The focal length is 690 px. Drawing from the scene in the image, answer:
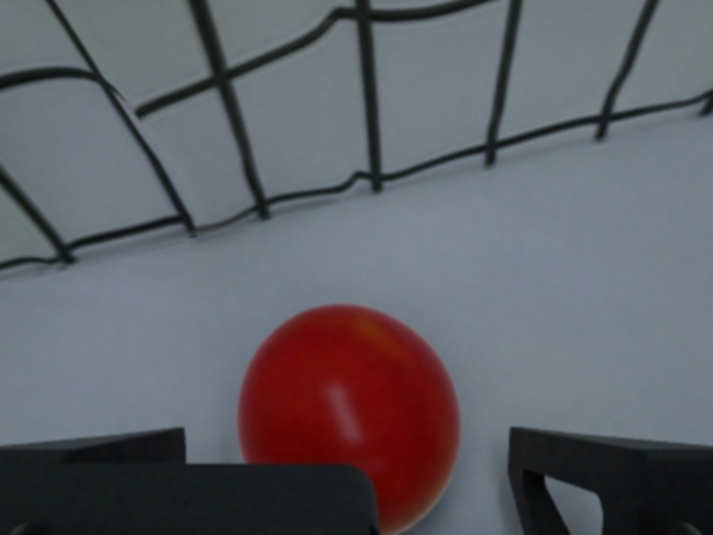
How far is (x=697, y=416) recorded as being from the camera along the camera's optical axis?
247 mm

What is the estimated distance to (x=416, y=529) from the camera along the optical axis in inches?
9.01

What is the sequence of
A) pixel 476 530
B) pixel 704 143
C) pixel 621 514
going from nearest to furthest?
pixel 621 514 → pixel 476 530 → pixel 704 143

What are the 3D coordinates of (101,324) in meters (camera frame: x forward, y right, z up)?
(0.269, -0.100, -0.022)

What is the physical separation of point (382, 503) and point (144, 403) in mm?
106

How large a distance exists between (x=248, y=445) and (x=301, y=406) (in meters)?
0.023

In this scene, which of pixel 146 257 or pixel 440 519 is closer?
pixel 440 519

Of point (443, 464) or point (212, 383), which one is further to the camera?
point (212, 383)

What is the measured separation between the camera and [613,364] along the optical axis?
0.257 m

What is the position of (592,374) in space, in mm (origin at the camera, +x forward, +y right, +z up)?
(255, 86, -39)

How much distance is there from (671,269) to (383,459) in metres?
0.156

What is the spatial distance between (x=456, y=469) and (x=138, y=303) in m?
0.138

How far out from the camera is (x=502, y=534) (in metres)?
0.228

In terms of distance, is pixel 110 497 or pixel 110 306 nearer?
pixel 110 497

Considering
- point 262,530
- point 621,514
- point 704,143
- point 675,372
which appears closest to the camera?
point 262,530

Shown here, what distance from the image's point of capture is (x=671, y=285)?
0.896ft

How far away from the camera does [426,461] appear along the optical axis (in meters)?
0.195

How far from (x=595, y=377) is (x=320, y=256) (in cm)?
11.5

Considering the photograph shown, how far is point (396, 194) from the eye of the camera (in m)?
0.298

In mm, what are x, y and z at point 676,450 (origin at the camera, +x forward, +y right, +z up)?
(119, 54, -31)

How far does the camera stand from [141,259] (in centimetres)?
28.3

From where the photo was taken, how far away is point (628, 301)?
27.0 cm

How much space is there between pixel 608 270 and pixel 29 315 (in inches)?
9.06
